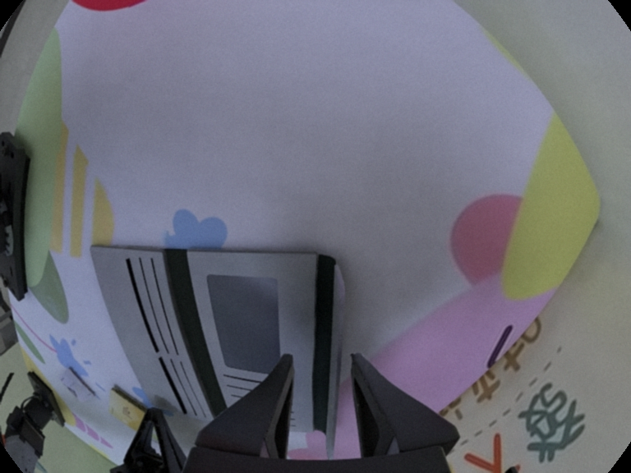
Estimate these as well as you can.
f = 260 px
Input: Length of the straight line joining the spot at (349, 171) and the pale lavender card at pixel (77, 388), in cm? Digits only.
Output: 46.3
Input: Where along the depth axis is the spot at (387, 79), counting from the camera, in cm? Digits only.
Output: 12.5
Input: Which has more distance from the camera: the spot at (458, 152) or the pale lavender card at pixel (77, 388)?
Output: pale lavender card at pixel (77, 388)
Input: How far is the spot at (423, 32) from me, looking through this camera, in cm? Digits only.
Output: 11.4
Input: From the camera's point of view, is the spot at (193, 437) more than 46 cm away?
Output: No
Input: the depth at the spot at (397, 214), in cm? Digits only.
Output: 14.8
